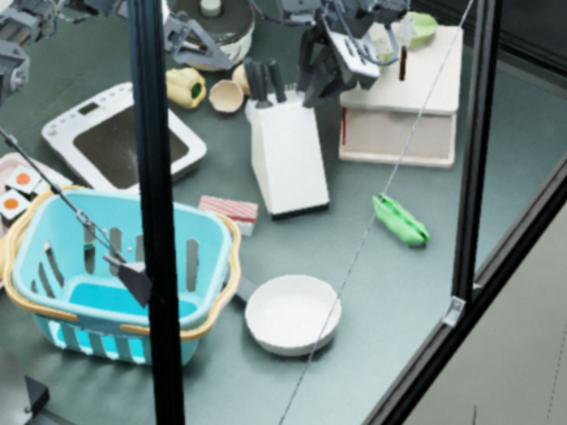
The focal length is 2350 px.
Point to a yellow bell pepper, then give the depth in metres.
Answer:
(180, 85), 3.052 metres

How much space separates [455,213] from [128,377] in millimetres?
479

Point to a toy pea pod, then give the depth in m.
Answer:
[392, 224], 2.929 m

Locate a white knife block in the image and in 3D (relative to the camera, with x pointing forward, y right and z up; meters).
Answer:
[282, 137], at (2.914, -0.002, 0.093)

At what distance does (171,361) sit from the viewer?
2097 millimetres

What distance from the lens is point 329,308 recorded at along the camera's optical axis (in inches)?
112.26

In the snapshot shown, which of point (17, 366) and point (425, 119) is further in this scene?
point (425, 119)

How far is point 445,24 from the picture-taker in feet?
10.45

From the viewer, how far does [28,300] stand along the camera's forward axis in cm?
271.6

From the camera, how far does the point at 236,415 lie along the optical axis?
2.76m

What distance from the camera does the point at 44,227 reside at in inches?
110.64

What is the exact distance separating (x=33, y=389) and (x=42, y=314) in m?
0.09

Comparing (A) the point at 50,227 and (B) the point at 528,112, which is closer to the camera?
(A) the point at 50,227

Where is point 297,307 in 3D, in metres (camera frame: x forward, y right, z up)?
(2.863, 0.017, -0.115)

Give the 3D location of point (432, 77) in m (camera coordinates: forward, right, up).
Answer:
(2.973, 0.188, 0.171)

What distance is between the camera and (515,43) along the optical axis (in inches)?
123.64

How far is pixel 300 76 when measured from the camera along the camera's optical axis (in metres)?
2.90

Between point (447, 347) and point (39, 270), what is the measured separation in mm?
513

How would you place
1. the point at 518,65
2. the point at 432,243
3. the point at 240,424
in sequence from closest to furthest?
the point at 240,424
the point at 432,243
the point at 518,65

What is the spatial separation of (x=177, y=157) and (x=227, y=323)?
25.3 cm
